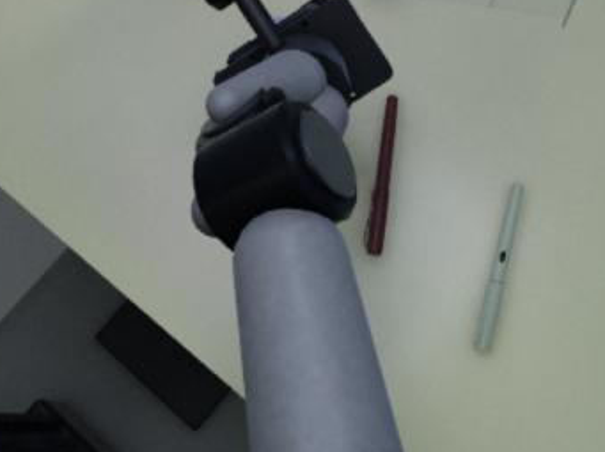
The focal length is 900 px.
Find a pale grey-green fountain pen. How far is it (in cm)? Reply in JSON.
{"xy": [488, 321], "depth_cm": 70.5}
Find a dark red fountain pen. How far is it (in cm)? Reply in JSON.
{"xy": [380, 206], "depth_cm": 73.9}
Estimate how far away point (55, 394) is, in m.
1.27
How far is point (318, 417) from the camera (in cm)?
34.3
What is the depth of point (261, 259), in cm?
38.6
